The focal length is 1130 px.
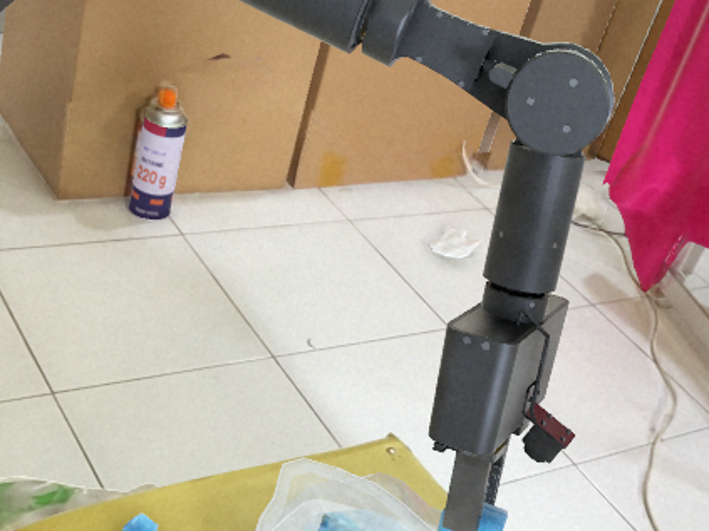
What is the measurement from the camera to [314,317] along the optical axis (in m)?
1.632

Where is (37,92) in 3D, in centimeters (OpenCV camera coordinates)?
(-47.8, -26.1, 173.4)

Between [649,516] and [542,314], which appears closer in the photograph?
[542,314]

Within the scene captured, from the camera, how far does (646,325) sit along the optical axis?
185.7cm

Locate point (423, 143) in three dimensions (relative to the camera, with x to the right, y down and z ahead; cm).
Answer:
(12.4, -21.9, 203.0)

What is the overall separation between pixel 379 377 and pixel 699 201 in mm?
588

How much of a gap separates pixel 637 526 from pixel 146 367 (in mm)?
659

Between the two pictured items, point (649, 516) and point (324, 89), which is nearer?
point (649, 516)

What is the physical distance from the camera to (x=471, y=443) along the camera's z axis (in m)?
0.676

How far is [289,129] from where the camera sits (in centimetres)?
185.5

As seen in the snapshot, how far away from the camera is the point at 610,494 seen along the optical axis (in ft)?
4.804

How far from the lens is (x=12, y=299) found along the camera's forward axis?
58.71 inches

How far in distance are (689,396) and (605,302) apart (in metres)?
0.242

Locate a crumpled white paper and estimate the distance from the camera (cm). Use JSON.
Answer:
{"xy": [451, 248], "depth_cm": 186.9}

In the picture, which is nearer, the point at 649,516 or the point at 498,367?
the point at 498,367

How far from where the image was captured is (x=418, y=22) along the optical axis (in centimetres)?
64.8

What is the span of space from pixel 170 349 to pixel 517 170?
0.882 meters

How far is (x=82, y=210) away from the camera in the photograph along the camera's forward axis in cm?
171.2
